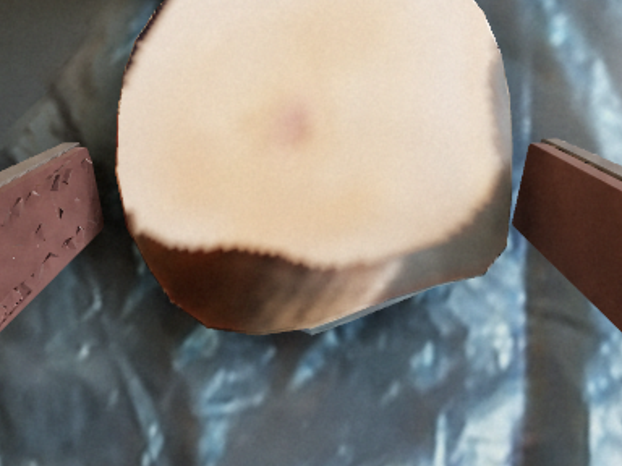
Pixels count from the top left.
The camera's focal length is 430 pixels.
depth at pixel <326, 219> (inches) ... 3.5
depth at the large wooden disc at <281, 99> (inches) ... 3.7
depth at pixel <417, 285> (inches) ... 3.4
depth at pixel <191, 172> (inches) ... 3.6
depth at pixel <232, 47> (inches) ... 3.7
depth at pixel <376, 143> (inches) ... 3.6
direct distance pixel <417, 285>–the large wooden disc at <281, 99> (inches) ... 1.9
